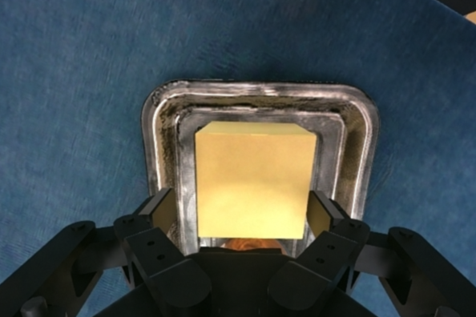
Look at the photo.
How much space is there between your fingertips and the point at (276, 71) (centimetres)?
approx. 10.8 centimetres

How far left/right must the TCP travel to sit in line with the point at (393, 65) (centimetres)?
12.1 centimetres right

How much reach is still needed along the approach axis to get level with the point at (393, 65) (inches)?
approx. 2.4 inches

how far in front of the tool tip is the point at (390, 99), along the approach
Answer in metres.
approx. 0.060 metres

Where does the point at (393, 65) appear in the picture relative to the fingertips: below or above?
above

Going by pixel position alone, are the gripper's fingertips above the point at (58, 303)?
yes

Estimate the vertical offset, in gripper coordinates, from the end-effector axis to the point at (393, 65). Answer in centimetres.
8.9 centimetres up

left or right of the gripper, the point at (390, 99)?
right

